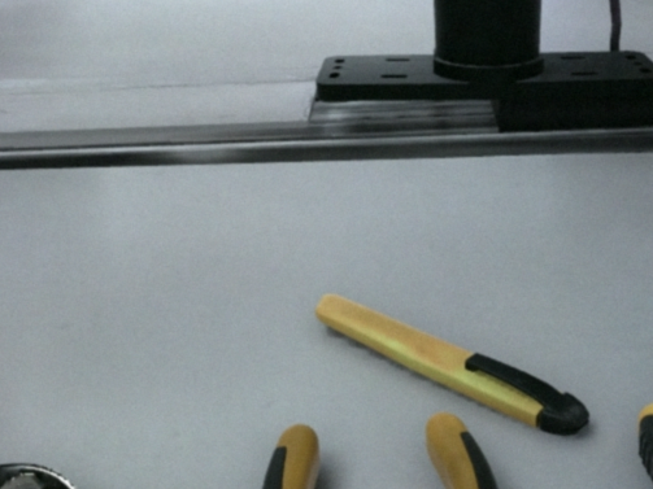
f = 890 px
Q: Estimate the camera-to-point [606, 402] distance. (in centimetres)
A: 25.7 centimeters
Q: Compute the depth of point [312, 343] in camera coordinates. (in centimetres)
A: 30.1 centimeters
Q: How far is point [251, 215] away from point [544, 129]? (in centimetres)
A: 20.0 centimeters
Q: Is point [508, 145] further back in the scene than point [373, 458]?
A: Yep
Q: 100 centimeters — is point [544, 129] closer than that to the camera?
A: Yep
